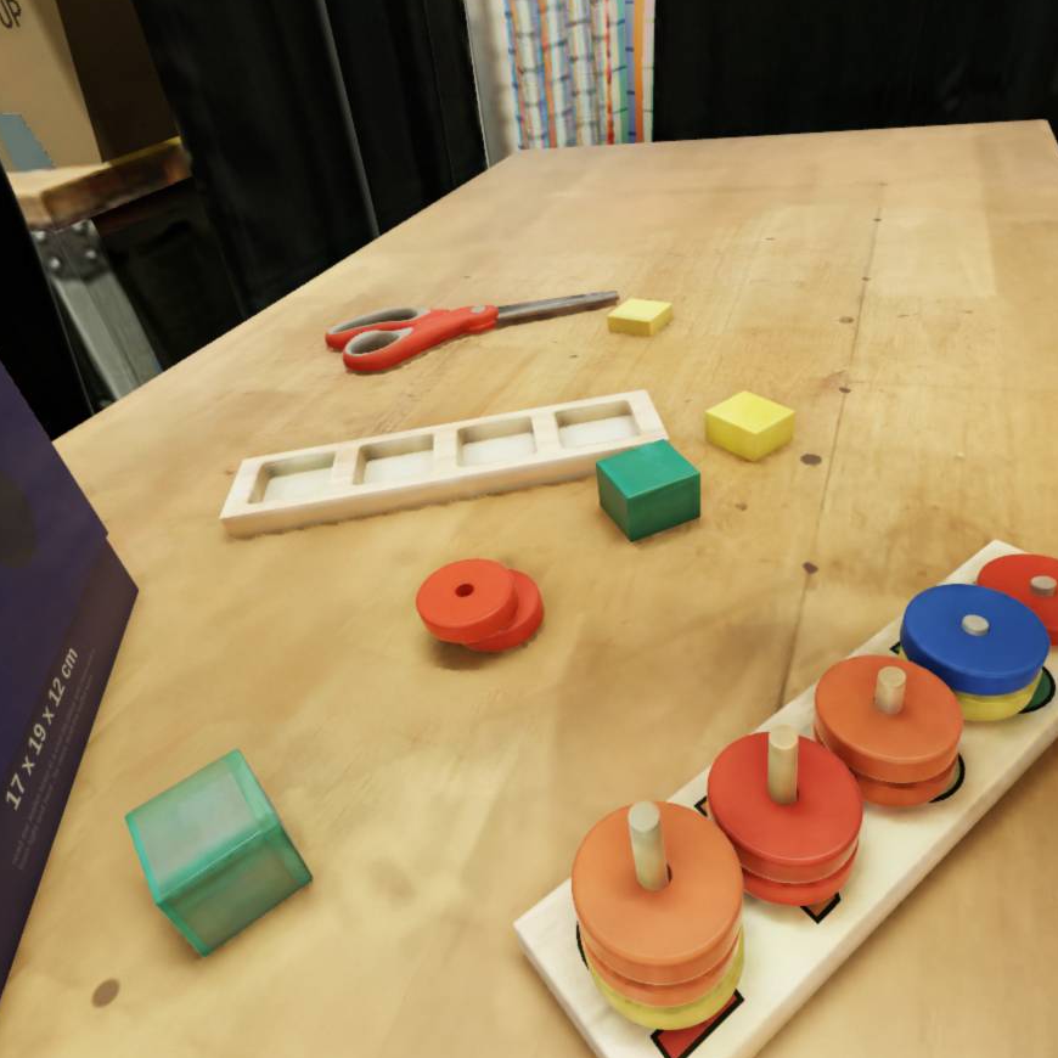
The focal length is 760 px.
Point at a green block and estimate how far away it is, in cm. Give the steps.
Location: (668, 496)
Endpoints: (636, 447), (663, 530)
Span in the image = √((663 - 636)² + (530 - 447)²) = 87 px
Real span ≈ 3.9 cm
Distance = focal length · real span / span in the image = 760 · 3.9 / 87 = 34.1 cm
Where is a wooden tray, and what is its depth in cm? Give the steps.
Location: (395, 480)
Endpoints: (226, 501), (662, 424)
Span in the image = √((662 - 226)² + (501 - 424)²) = 443 px
Real span ≈ 21.2 cm
Distance = focal length · real span / span in the image = 760 · 21.2 / 443 = 36.4 cm
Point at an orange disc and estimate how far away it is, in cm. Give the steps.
Location: (677, 924)
Endpoints: (571, 893), (743, 893)
Span in the image = 743 - 571 = 172 px
Real span ≈ 3.6 cm
Distance = focal length · real span / span in the image = 760 · 3.6 / 172 = 15.9 cm
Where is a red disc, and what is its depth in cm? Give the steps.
Location: (473, 587)
Endpoints: (420, 616), (515, 585)
Span in the image = √((515 - 420)² + (616 - 585)²) = 100 px
Real span ≈ 3.6 cm
Distance = focal length · real span / span in the image = 760 · 3.6 / 100 = 27.4 cm
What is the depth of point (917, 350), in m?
0.424
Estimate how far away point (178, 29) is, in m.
0.644
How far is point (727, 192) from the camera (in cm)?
71.7
